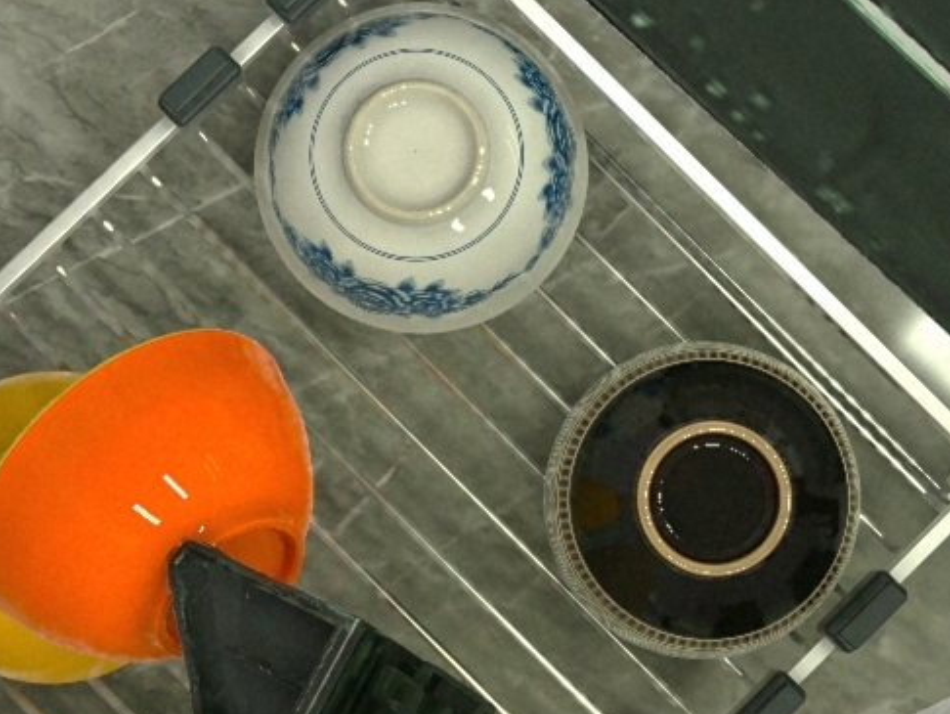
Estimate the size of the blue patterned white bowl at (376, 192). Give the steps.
Physical span ≈ 11.9 cm
Edge pixels: (304, 285), (538, 51)
Apparent span = √((538 - 304)² + (285 - 51)²) = 331 px
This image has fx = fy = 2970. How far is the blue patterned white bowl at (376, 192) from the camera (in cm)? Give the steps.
Distance = focal length × physical span / apparent span = 2970 × 11.9 / 331 = 106.8 cm
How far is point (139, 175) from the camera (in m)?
1.120
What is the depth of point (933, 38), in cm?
113.1
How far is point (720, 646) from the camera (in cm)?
103.8
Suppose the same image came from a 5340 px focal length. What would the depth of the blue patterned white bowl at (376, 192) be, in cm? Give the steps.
Distance = focal length × physical span / apparent span = 5340 × 11.9 / 331 = 192.0 cm
